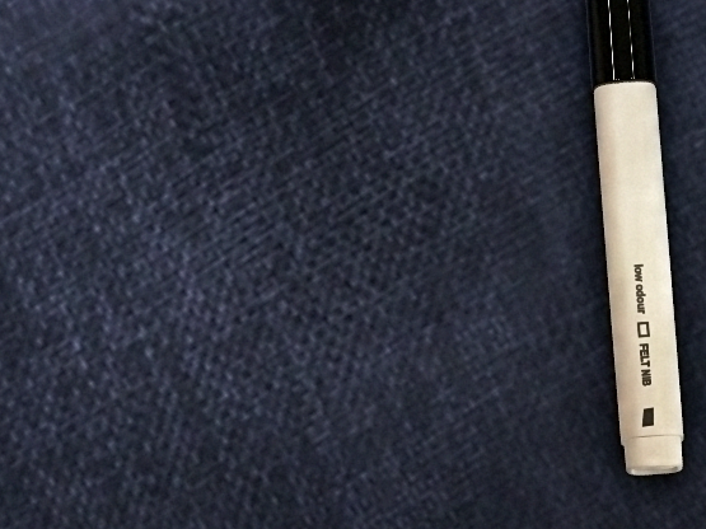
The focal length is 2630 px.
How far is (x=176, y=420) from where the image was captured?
73.5 centimetres

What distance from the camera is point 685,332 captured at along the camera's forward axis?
0.719 metres

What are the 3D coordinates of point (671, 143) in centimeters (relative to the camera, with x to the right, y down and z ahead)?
(8.9, -3.4, 73.2)

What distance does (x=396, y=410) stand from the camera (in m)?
0.726

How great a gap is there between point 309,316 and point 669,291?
0.334 ft

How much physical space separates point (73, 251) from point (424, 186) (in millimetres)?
102

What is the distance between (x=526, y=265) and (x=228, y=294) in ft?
0.277

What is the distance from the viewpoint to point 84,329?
74.5 centimetres

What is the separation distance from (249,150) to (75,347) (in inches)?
2.94

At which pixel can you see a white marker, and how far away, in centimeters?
[637,135], 71.6 centimeters

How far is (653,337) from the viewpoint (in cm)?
70.3

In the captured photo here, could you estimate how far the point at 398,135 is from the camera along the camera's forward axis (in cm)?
74.5

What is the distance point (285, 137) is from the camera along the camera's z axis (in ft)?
2.459

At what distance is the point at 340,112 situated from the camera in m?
0.749

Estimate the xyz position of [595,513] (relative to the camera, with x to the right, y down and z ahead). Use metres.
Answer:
(0.066, 0.067, 0.711)
